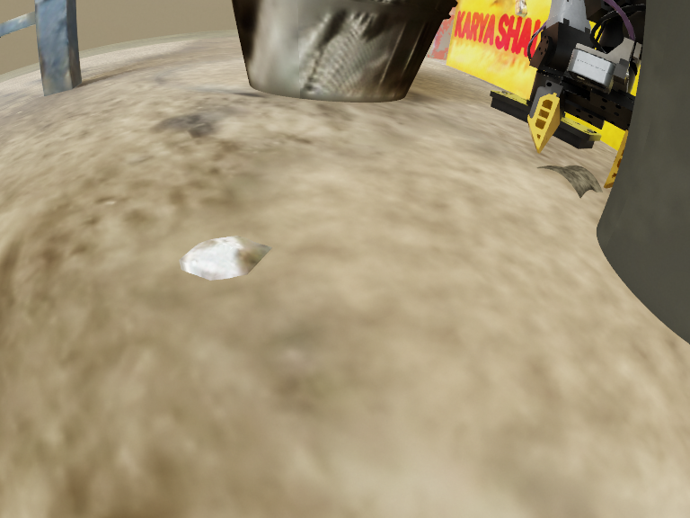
Report the depth value at the point at x=274, y=81. roughly 409 mm
Where along the depth axis is the point at x=552, y=32, counting from the camera? roughly 389 mm
how far between the dark grey sandpaper sheet at x=583, y=175 and the white scrap at x=242, y=260 roughly 341 mm
i need the depth for the white scrap at x=242, y=260 roughly 156 mm
What's the spatial distance between the point at x=210, y=279 and the blue steel post at x=59, y=40? roughly 725 mm
How much distance separates the camera from the point at x=667, y=37? roughly 112 mm
Find the depth of the blue steel post at x=59, y=40. roughly 441 mm
For this image, determine the depth of the point at x=210, y=279. roughly 147 mm
